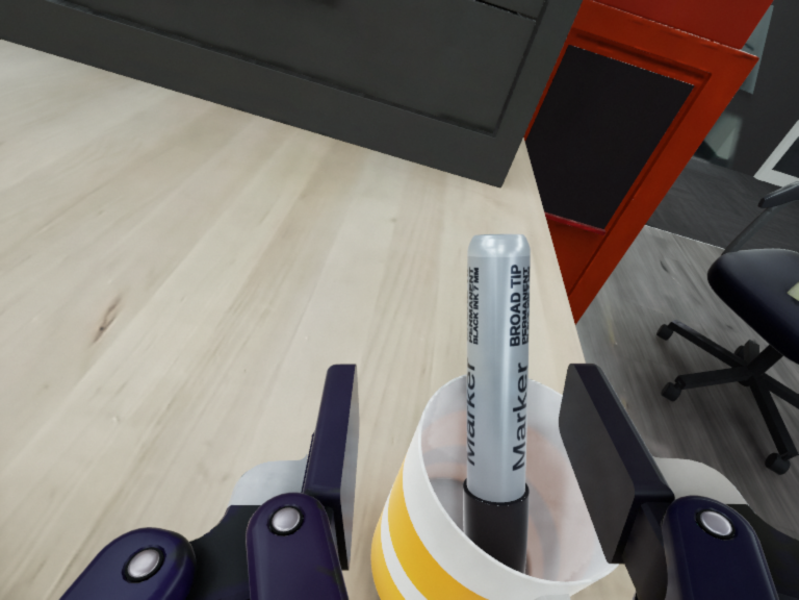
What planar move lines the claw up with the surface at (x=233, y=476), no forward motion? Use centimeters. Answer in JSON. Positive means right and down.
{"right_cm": -8.8, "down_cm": 9.0}
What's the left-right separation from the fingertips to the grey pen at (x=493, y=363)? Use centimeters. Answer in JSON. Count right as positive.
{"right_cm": 1.5}
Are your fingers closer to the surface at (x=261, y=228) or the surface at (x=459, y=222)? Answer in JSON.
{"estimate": "surface at (x=261, y=228)"}
